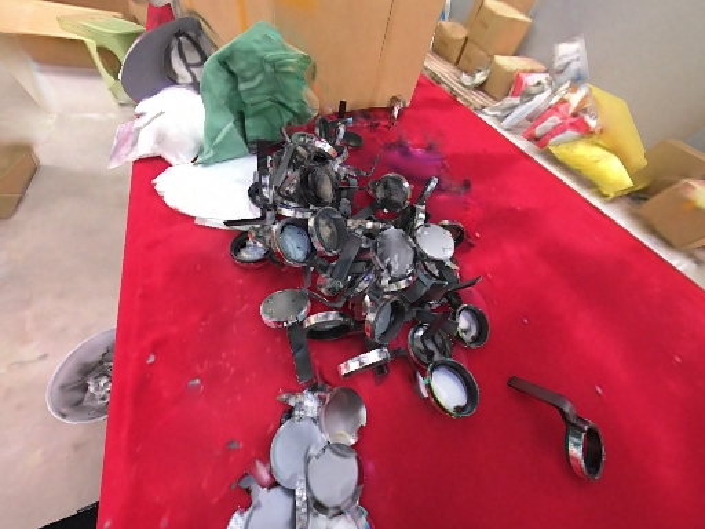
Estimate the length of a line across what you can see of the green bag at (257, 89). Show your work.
Real size: about 26.7 cm
Opposite edges: (203, 125), (309, 55)
Apparent size = sqrt((309 - 203)^2 + (125 - 55)^2) = 127 px
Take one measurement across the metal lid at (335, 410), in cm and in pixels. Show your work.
Real size: about 5.7 cm
Opposite edges: (319, 415), (363, 404)
Apparent size = sqrt((363 - 319)^2 + (415 - 404)^2) = 45 px
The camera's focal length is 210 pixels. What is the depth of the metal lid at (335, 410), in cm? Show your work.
Distance from the camera = focal length * real size / apparent size = 210 * 5.7 / 45 = 26.6 cm
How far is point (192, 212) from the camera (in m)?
0.38
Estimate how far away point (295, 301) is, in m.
0.30
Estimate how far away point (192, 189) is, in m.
0.40
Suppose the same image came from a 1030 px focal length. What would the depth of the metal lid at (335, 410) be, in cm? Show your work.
Distance from the camera = focal length * real size / apparent size = 1030 * 5.7 / 45 = 130.5 cm
